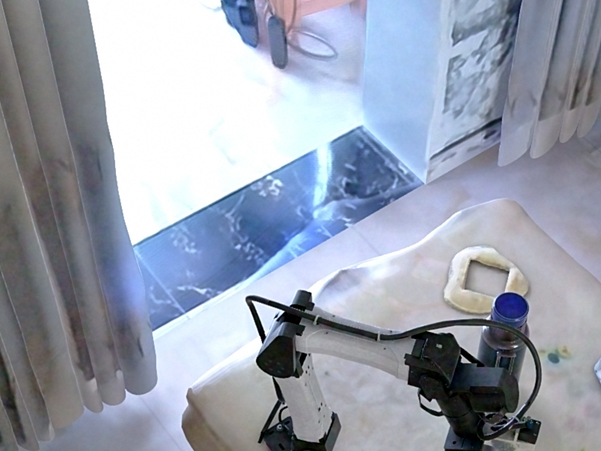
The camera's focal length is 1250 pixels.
**Looking at this photo, what's the depth of point column 543, row 448? Measure in metres. Round it. Just the number.**
2.3

**How far from the camera would you say point column 386, row 179 is? Measure in metres. Round it. Just the number.**
3.8

**Point column 214, row 255 from point column 297, row 341, distance? Measure in metres. Round it. Just the number.**
1.7

**In terms of depth, which comes first from the camera: point column 509, row 261 or point column 236, row 234?**
point column 509, row 261

**Tell me how far into the scene point column 214, row 255 sits, measured from the camera. Measure in metres. Round it. Just the number.**
3.6

